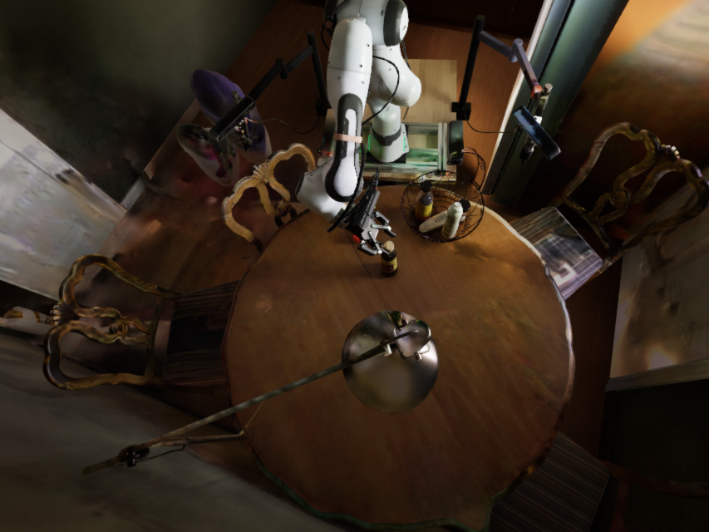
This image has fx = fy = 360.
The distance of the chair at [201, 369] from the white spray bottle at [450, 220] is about 1.20m.
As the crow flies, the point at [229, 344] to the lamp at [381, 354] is 0.83m.
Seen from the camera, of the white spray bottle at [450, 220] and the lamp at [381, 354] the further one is the white spray bottle.
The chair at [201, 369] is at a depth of 1.56m.
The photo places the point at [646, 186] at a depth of 1.36m.
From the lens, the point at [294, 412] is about 1.18m away.
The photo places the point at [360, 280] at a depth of 1.34m.
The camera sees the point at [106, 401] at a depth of 1.49m.
